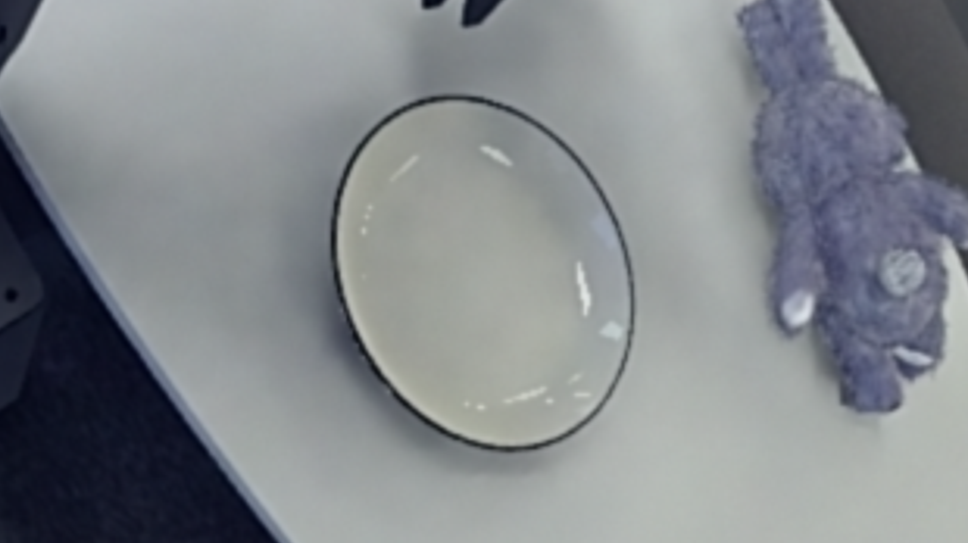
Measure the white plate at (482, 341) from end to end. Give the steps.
Real size ≈ 18.1 cm
Edge pixels: (400, 109), (565, 438)
Size in the image = sqrt((565 - 400)^2 + (438 - 109)^2) = 368 px
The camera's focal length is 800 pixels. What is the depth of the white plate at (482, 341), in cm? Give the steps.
Depth = focal length * real size / size in the image = 800 * 18.1 / 368 = 39.3 cm
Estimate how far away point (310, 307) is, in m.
0.365
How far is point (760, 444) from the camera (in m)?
0.521
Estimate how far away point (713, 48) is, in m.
0.603
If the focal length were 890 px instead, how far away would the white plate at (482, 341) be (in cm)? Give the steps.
Depth = focal length * real size / size in the image = 890 * 18.1 / 368 = 43.8 cm
